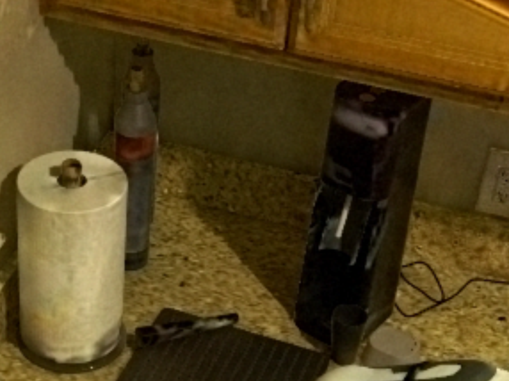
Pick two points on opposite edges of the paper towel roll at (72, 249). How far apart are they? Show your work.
Actual size ≈ 32.2 cm
Endpoints: (72, 151), (72, 363)
Size in pixels = 363 - 151 = 212 px
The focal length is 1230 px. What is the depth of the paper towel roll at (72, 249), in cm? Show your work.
Depth = focal length * actual size / size in pixels = 1230 * 32.2 / 212 = 186.8 cm
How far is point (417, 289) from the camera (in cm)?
206.3
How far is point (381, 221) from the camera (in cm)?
180.9
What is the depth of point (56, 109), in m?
1.95
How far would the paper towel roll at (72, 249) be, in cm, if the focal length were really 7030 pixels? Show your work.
Depth = focal length * actual size / size in pixels = 7030 * 32.2 / 212 = 1067.8 cm
